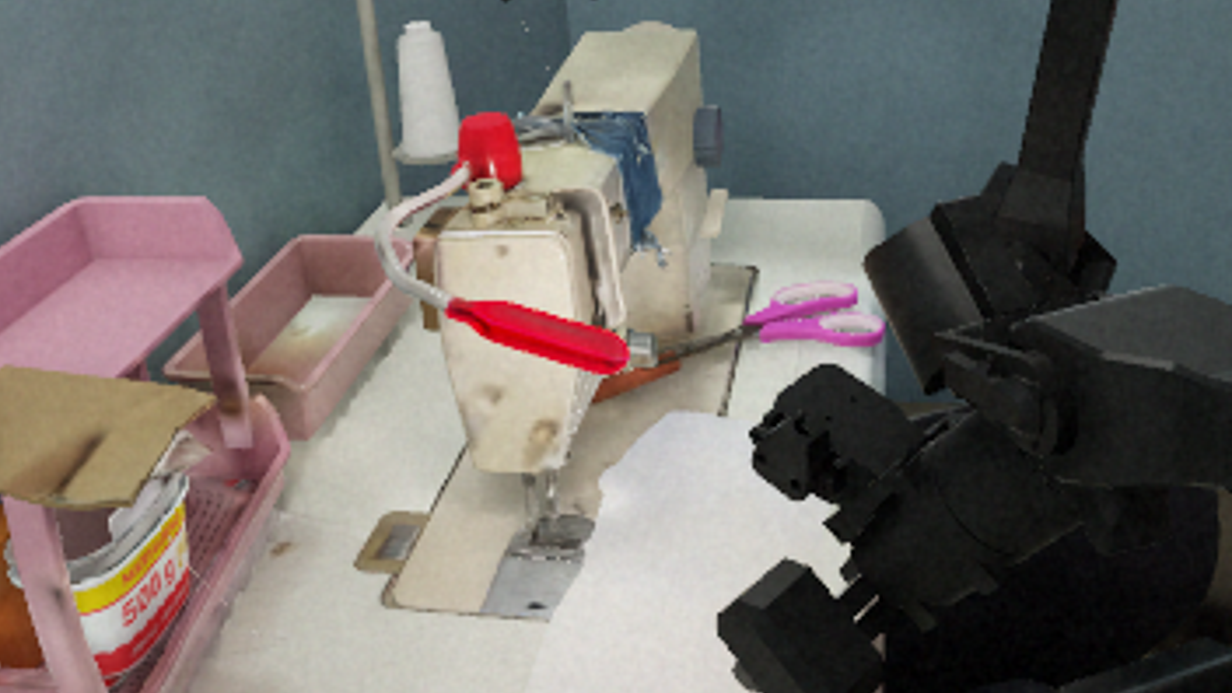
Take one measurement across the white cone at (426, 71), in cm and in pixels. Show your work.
True size ≈ 12.9 cm
Endpoints: (423, 21), (432, 156)
Size in pixels = √((432 − 423)² + (156 − 21)²) = 135 px
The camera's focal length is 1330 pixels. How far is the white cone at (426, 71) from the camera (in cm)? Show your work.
Depth = focal length × true size / size in pixels = 1330 × 12.9 / 135 = 127.1 cm
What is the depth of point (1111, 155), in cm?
209.7
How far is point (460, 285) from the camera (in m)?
0.75
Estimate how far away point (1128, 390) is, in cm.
41.7
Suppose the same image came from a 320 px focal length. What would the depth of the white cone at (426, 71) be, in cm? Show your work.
Depth = focal length × true size / size in pixels = 320 × 12.9 / 135 = 30.6 cm
